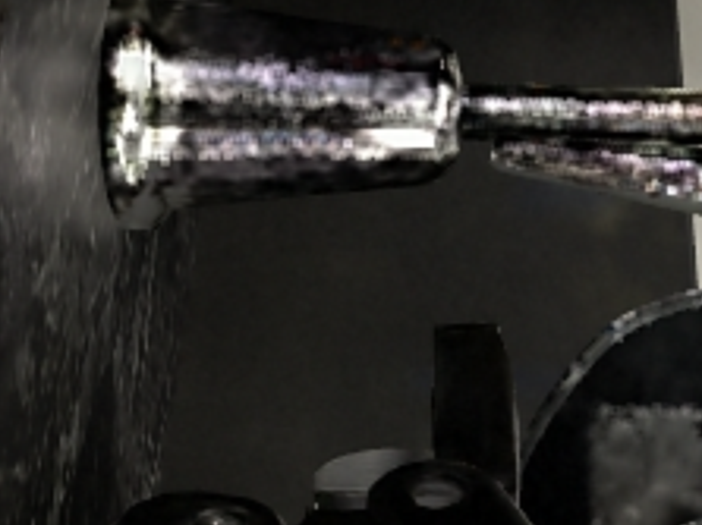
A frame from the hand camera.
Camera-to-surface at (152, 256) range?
25.8 centimeters
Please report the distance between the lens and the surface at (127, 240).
23.9 centimeters
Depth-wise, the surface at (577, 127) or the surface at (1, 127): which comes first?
The surface at (1, 127)
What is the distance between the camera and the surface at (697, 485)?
15.0 centimeters
